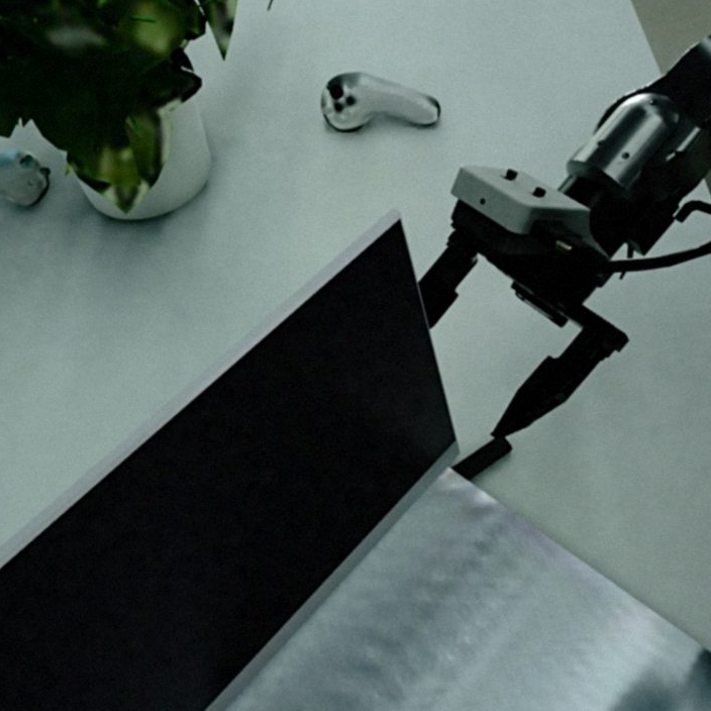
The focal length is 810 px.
> For this image, is the camera closer to the surface at (509, 665) or not, when compared with the controller near (363, 98)? (Y/N)
Y
> Please tell me the depth of the surface at (26, 161) as seen from the camera. Report lengths in cm. Digits only.
83.9
> Estimate the distance between the camera and the surface at (97, 671). Report lengths in cm. Digits only.
40.5
> I'm trying to tell which is farther from the camera, the surface at (444, 357) or the surface at (70, 642).
surface at (444, 357)
> Estimate the distance between the camera and the surface at (367, 174). Report lengths in cm. Digits only.
83.2
